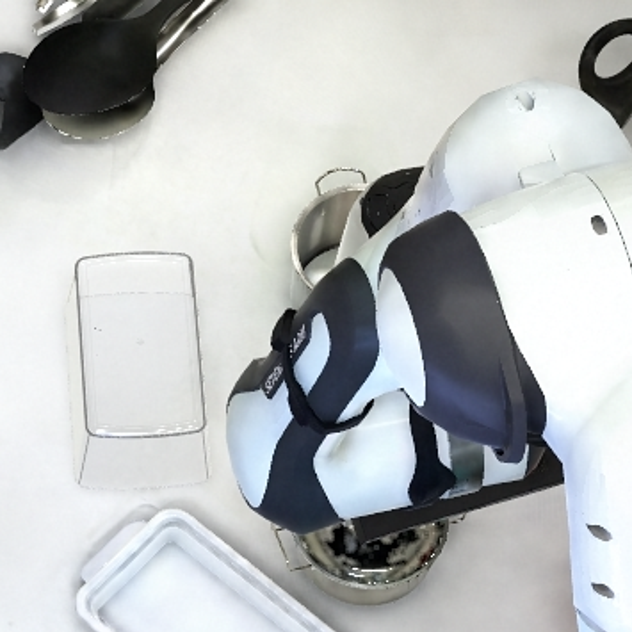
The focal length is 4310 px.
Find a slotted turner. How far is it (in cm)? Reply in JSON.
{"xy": [24, 118], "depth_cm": 287.2}
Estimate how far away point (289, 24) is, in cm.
295.0
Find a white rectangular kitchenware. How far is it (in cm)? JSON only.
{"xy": [161, 572], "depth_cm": 273.7}
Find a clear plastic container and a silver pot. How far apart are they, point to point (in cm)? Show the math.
Clear plastic container: pixel (121, 440), depth ≈ 272.0 cm
Silver pot: pixel (378, 595), depth ≈ 271.9 cm
Gap across the image ≈ 18.9 cm
Depth gap = 272.0 - 271.9 = 0.1 cm
Distance = √(gap across the image² + depth gap²) = √(18.9² + 0.1²) = 18.9 cm
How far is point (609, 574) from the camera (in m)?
1.97
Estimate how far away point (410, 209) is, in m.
2.18
